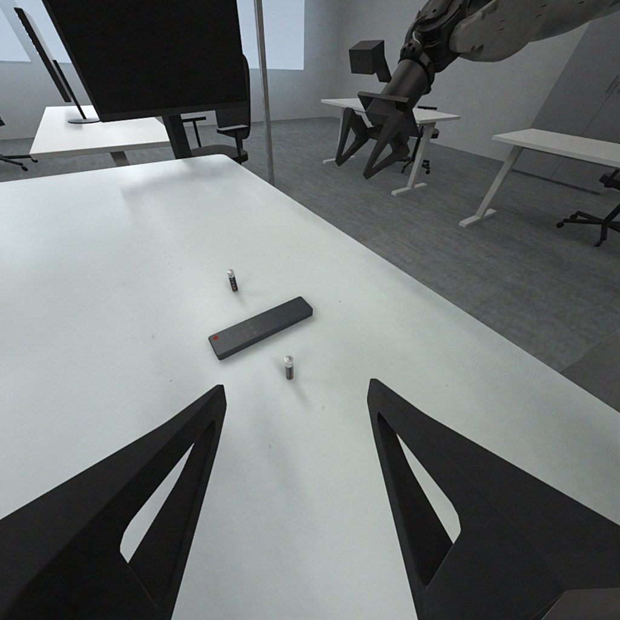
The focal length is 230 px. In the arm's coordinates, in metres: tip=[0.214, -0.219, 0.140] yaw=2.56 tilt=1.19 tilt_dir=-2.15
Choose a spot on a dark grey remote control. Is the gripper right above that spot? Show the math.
Dark grey remote control: at (223, 339)
Spot straight below the gripper: (298, 463)
Gap right in the picture ≈ -0.102 m
Gap up in the picture ≈ 0.141 m
Picture right, in the arm's axes = (cos(yaw), sin(yaw)) = (cos(2.56), sin(2.56)) = (-0.836, 0.549)
Picture up, in the arm's axes = (-sin(yaw), cos(yaw)) = (-0.549, -0.836)
Move = gap right * picture right + gap up * picture up = -0.102 * (-0.836, 0.549) + 0.141 * (-0.549, -0.836) = (0.008, -0.174) m
Target = tip + move = (0.214, -0.219) + (0.008, -0.174) = (0.222, -0.393) m
Length of the move = sqrt(0.008^2 + (-0.174)^2) = 0.174 m
Lined up (within 0.02 m)? 0.174 >= 0.02, so no
